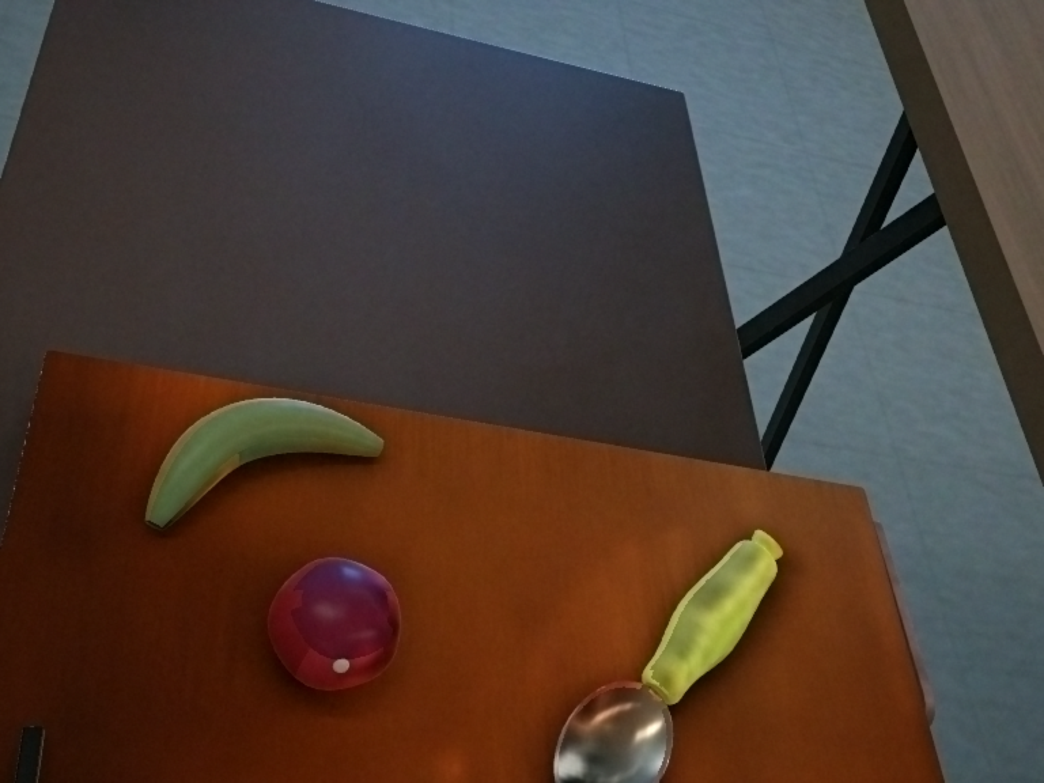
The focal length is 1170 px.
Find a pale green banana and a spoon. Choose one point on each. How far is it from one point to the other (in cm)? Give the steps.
Pale green banana: pixel (235, 430), depth ≈ 41.2 cm
Spoon: pixel (638, 733), depth ≈ 41.4 cm
Difference in the image plane ≈ 17.8 cm
Depth difference = 41.4 - 41.2 = 0.2 cm
Straight-line distance = √(difference in the image plane² + depth difference²) = √(17.8² + 0.2²) = 17.8 cm
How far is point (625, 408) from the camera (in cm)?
53.6
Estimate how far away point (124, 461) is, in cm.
41.5
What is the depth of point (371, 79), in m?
0.615
